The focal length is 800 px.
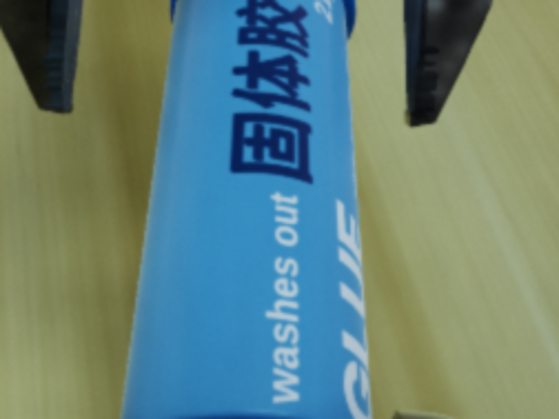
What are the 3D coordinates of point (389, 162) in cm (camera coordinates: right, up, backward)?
(2.8, 1.2, -20.6)

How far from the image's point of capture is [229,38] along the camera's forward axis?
92 millimetres

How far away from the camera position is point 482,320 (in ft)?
0.588

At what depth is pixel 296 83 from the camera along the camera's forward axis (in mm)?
89

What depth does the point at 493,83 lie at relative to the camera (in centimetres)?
22.3

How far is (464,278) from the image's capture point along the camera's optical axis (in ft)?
0.609

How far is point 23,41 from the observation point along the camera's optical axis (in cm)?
10.3

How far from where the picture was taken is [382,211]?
0.645ft

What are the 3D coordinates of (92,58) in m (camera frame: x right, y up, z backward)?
(-0.053, 0.043, -0.227)

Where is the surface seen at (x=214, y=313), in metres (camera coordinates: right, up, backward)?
(-0.006, -0.009, -0.071)

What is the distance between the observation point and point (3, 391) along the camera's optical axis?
168 mm

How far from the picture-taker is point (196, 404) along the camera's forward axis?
66 millimetres
